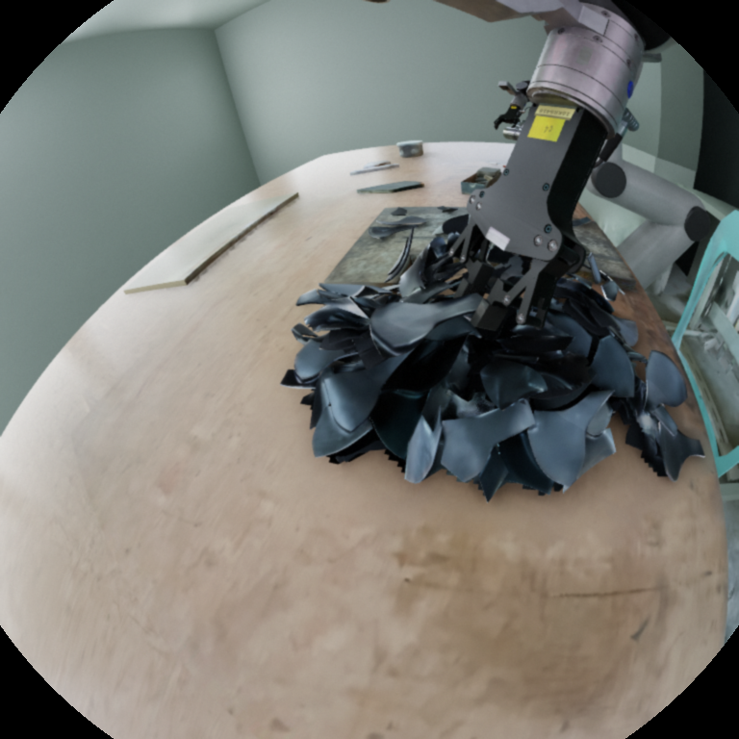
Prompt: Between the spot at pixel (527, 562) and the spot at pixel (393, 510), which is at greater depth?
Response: the spot at pixel (393, 510)

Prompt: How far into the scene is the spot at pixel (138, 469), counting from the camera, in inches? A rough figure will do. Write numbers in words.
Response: ten inches

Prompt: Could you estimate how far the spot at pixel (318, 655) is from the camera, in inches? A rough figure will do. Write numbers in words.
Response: five inches

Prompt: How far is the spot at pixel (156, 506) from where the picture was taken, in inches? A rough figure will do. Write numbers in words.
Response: nine inches

